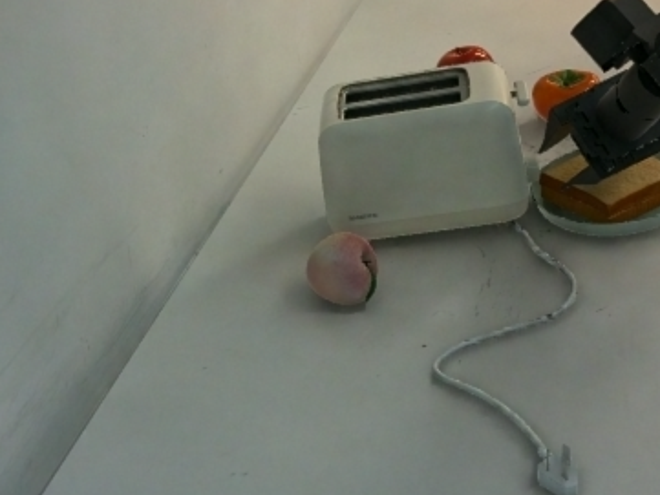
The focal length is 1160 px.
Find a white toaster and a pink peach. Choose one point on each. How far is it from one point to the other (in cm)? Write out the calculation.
White toaster: pixel (448, 141), depth ≈ 125.5 cm
Pink peach: pixel (340, 256), depth ≈ 123.0 cm
Difference in the image plane ≈ 17.2 cm
Depth difference = 125.5 - 123.0 = 2.5 cm
Straight-line distance = sqrt(difference in the image plane^2 + depth difference^2) = sqrt(17.2^2 + 2.5^2) = 17.4 cm
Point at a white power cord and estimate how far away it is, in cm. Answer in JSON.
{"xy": [553, 477], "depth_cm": 97.0}
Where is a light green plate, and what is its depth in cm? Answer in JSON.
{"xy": [646, 221], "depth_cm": 124.8}
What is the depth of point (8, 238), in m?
1.081
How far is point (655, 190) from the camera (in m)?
1.278
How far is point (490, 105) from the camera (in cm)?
123.7
